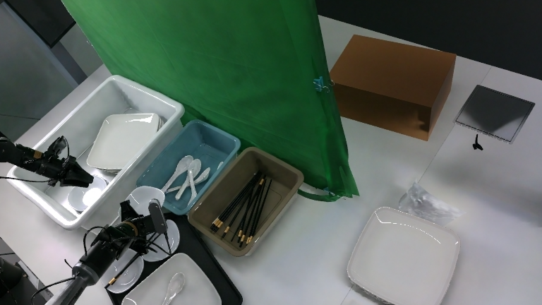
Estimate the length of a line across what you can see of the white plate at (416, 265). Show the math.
True span ≈ 24.0 cm
Opposite edges: (357, 241), (451, 278)
Apparent span = √((451 − 357)² + (278 − 241)²) = 101 px
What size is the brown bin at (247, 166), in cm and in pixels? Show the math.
True span ≈ 30.7 cm
Opposite edges: (213, 241), (279, 159)
Apparent span = √((279 − 213)² + (241 − 159)²) = 105 px
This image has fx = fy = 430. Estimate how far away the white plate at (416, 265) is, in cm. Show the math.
Distance from the camera = focal length × true span / apparent span = 430 × 24.0 / 101 = 102.2 cm
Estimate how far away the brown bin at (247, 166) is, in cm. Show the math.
Distance from the camera = focal length × true span / apparent span = 430 × 30.7 / 105 = 125.7 cm
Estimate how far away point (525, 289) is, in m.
1.027
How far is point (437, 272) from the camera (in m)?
1.063
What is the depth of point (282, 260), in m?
1.202
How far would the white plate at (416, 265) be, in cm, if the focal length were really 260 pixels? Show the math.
Distance from the camera = focal length × true span / apparent span = 260 × 24.0 / 101 = 61.8 cm
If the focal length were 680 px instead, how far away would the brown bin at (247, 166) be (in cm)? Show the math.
Distance from the camera = focal length × true span / apparent span = 680 × 30.7 / 105 = 198.8 cm
